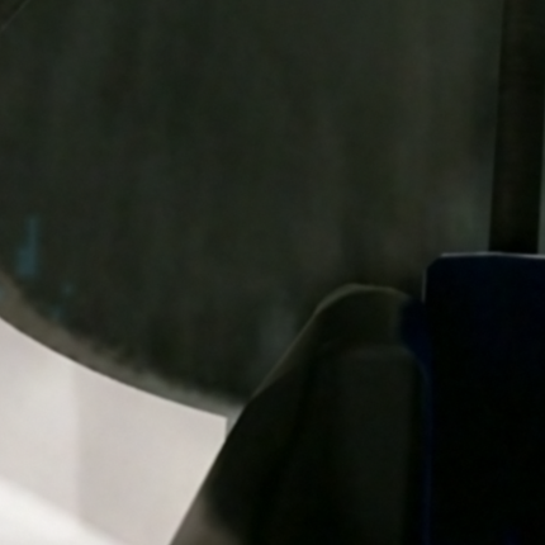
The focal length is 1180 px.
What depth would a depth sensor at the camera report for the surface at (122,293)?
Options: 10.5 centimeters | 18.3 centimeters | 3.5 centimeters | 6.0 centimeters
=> 10.5 centimeters
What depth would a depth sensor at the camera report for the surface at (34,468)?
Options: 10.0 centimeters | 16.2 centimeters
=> 16.2 centimeters
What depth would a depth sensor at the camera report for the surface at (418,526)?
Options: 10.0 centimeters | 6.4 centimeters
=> 6.4 centimeters
